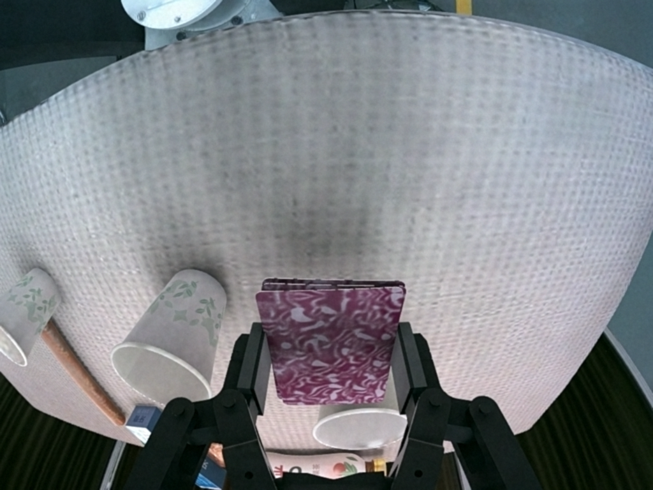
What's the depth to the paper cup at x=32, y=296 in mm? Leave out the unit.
205
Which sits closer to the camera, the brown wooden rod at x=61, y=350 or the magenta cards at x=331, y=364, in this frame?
magenta cards
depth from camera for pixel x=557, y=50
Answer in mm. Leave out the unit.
134
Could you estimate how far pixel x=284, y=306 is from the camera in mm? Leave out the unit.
119
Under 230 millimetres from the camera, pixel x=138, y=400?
no
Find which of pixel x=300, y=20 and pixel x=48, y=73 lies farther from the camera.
pixel x=48, y=73
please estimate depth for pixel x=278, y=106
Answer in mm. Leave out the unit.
165
